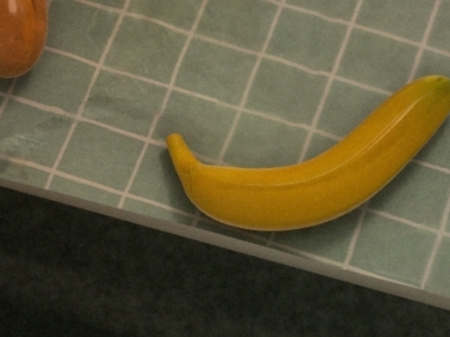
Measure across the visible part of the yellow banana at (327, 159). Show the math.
Physical size ~ 14.9 cm
Edge pixels: (186, 192), (431, 136)
Size in the image = sqrt((431 - 186)**2 + (192 - 136)**2) = 251 px
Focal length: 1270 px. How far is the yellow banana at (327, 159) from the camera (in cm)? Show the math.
Depth = focal length * physical size / size in the image = 1270 * 14.9 / 251 = 75.4 cm
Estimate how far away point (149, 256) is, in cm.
155.9
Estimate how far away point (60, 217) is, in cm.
157.9
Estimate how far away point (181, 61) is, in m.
0.805
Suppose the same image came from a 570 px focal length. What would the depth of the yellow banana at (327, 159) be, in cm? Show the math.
Depth = focal length * physical size / size in the image = 570 * 14.9 / 251 = 33.8 cm
